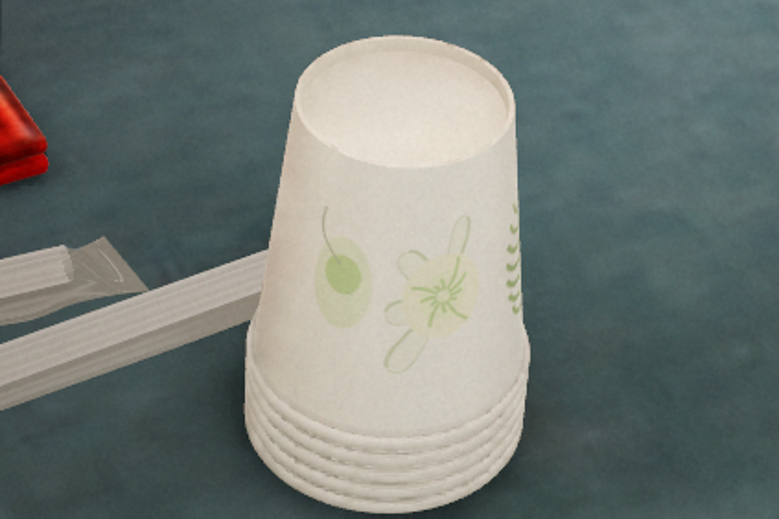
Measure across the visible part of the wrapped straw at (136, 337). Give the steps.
Actual size ~ 1.7 cm
Edge pixels: (123, 300), (144, 358)
Apparent size = sqrt((144 - 123)**2 + (358 - 300)**2) = 62 px
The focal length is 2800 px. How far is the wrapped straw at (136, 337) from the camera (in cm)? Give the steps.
Distance from the camera = focal length * actual size / apparent size = 2800 * 1.7 / 62 = 76.8 cm
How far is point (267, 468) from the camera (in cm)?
70.5
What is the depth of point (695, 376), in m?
0.75
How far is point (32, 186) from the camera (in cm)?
78.2
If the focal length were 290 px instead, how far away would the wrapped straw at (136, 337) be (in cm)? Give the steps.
Distance from the camera = focal length * actual size / apparent size = 290 * 1.7 / 62 = 8.0 cm
